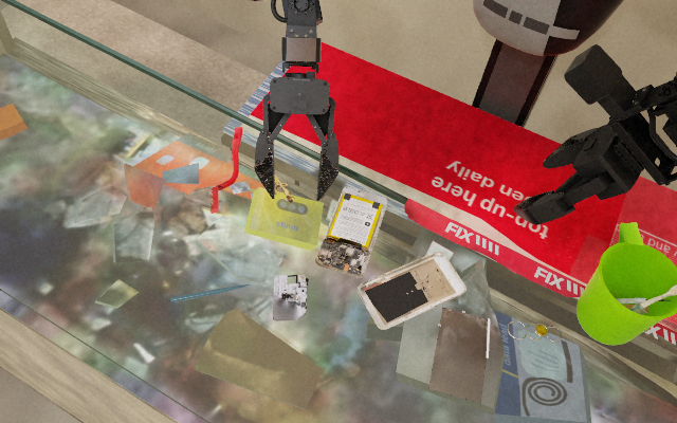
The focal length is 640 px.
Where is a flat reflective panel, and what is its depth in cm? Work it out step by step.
Position in the image: (462, 362)
Edge pixels: (434, 350), (486, 359)
Size in pixels = √((486 - 434)² + (359 - 350)²) = 53 px
Physical size ≈ 7.5 cm
Depth = focal length · physical size / size in pixels = 640 · 7.5 / 53 = 90.6 cm
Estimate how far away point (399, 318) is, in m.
0.942
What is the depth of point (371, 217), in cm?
102.9
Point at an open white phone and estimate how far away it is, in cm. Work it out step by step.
Position in the image: (357, 228)
Edge pixels: (328, 227), (374, 242)
Size in pixels = √((374 - 328)² + (242 - 227)²) = 48 px
Physical size ≈ 7.7 cm
Depth = focal length · physical size / size in pixels = 640 · 7.7 / 48 = 102.7 cm
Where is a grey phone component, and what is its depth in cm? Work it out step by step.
Position in the image: (288, 294)
Edge pixels: (272, 298), (306, 298)
Size in pixels = 306 - 272 = 34 px
Physical size ≈ 4.9 cm
Depth = focal length · physical size / size in pixels = 640 · 4.9 / 34 = 92.2 cm
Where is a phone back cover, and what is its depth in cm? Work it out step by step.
Position in the image: (394, 304)
Edge pixels: (401, 266), (422, 312)
Size in pixels = √((422 - 401)² + (312 - 266)²) = 51 px
Physical size ≈ 8.0 cm
Depth = focal length · physical size / size in pixels = 640 · 8.0 / 51 = 100.4 cm
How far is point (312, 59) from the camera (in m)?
0.751
